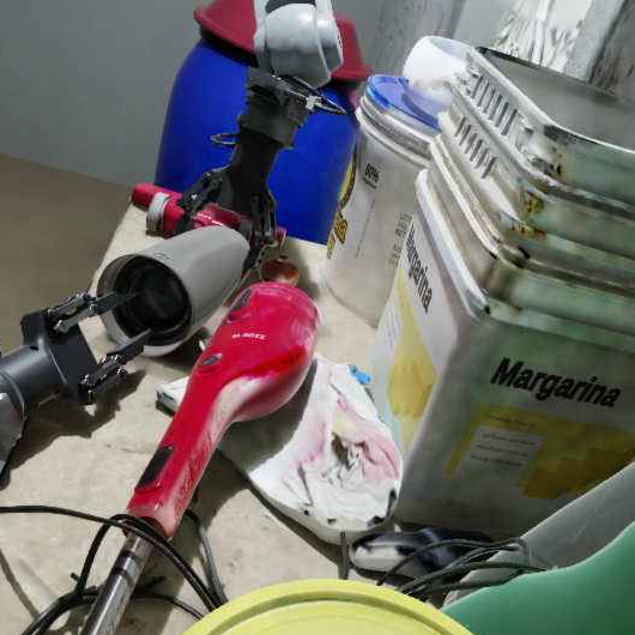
Farther one, the rectangular tub near (506, 209) or the spot at pixel (85, 398)?
a) the spot at pixel (85, 398)
b) the rectangular tub near (506, 209)
Answer: a
does the spot at pixel (412, 265) sit closer to the lens than the spot at pixel (451, 580) does
a) Yes
b) No
Answer: b
I'd like to know the distance between the spot at pixel (585, 233) and the rectangular tub near (506, 209).
a) 8.5 cm
b) 12.5 cm
c) 5.8 cm
Answer: c
Determine whether the spot at pixel (314, 618) or the spot at pixel (324, 170) is closer to the camera.
a) the spot at pixel (314, 618)
b) the spot at pixel (324, 170)
Answer: a
Range to the spot at pixel (585, 233)?
a) 49.1 cm
b) 399.8 cm
c) 198.7 cm
d) 98.8 cm
Answer: a
What's the distance from my viewpoint to the spot at pixel (140, 288)?
a) 125.1 cm
b) 77.1 cm
Answer: b
What distance is there between the spot at pixel (412, 265) and the spot at pixel (140, 288)?
a) 28.9 cm
b) 16.1 cm
c) 9.0 cm
Answer: a
